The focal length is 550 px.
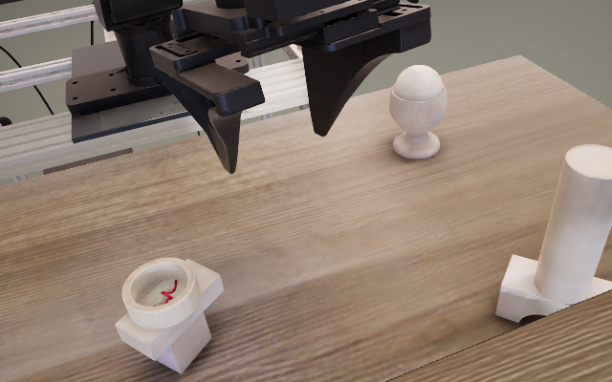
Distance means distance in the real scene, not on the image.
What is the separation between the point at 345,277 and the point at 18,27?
2.481 feet

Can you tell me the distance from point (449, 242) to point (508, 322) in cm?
7.8

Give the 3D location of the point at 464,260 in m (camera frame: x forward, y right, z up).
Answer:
(0.390, 0.113, -0.049)

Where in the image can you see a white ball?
(416, 85)

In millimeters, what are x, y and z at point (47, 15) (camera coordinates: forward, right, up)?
(874, -413, 280)

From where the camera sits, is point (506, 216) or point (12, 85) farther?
point (12, 85)

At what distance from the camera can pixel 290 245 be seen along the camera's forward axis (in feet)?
1.368

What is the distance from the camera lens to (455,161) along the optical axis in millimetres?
482

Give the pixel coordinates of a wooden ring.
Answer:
(181,271)

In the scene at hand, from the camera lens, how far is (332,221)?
43.5 centimetres

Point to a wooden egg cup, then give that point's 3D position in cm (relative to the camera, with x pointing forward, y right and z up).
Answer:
(432,110), at (45.6, 10.6, 6.7)

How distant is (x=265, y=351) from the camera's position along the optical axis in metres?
0.344

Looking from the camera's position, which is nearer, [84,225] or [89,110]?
[84,225]

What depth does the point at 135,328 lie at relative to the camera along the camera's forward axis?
1.010ft

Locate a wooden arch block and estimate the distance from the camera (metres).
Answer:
(513, 297), 0.333 metres

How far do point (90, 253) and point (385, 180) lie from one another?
24.9 cm

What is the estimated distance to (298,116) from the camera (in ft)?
1.859

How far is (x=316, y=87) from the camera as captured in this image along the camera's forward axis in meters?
0.343

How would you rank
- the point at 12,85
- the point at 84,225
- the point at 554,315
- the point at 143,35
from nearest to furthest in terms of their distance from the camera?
1. the point at 554,315
2. the point at 84,225
3. the point at 143,35
4. the point at 12,85

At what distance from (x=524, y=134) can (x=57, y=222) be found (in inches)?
16.64

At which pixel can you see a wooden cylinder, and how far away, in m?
[579, 258], 0.293 m

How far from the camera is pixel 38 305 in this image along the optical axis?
15.43 inches
